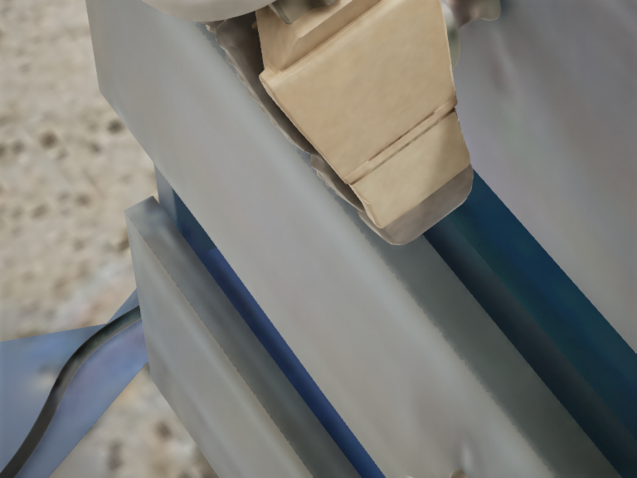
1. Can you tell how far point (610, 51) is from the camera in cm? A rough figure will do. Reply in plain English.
I'd estimate 53 cm.
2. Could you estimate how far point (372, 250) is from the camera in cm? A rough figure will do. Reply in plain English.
It's roughly 76 cm from the lens.
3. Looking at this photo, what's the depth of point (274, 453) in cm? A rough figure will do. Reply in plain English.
Close to 101 cm.
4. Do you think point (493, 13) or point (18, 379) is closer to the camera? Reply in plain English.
That would be point (493, 13).
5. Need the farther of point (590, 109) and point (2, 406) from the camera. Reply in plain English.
Point (2, 406), I'd say.
